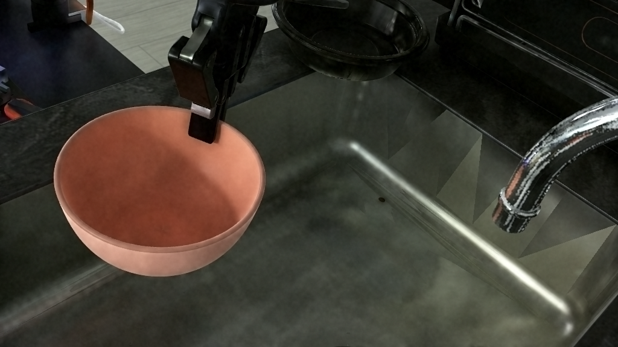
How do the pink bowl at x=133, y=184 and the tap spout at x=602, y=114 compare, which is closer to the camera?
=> The tap spout
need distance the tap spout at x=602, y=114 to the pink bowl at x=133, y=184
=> 15.0 inches
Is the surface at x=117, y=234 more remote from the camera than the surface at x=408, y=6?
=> No
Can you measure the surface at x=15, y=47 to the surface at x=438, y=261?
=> 24.4 inches
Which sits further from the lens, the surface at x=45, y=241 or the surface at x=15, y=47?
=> The surface at x=15, y=47
